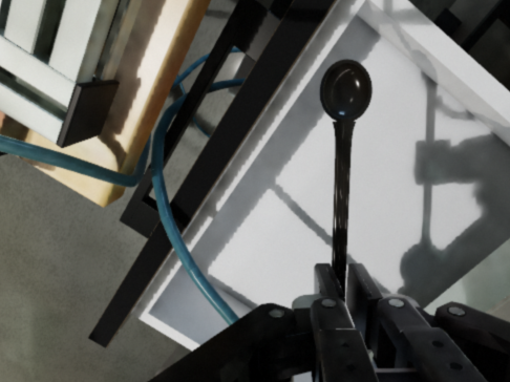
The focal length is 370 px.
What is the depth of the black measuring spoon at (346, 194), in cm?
15.6
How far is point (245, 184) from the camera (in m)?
0.37
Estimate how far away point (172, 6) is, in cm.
19.0
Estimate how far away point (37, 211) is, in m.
1.24
